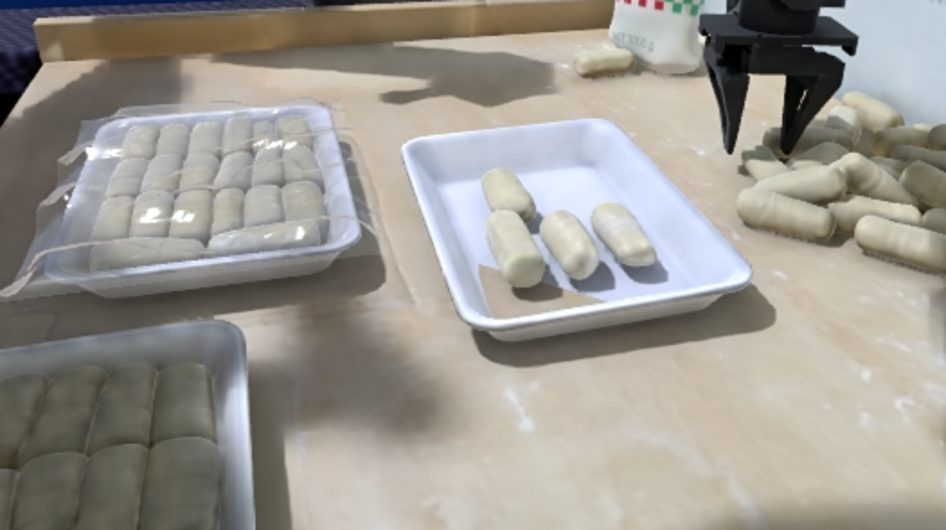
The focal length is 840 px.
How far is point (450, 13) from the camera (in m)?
0.97
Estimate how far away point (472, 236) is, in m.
0.56
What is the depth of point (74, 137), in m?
0.69
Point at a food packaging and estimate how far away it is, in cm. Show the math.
Location: (112, 236)
Endpoints: (38, 207), (364, 167)
Size in pixels = sqrt((364 - 38)^2 + (207 - 167)^2) = 328 px
Physical size ≈ 19.9 cm
Distance = focal length * physical size / size in pixels = 840 * 19.9 / 328 = 51.0 cm
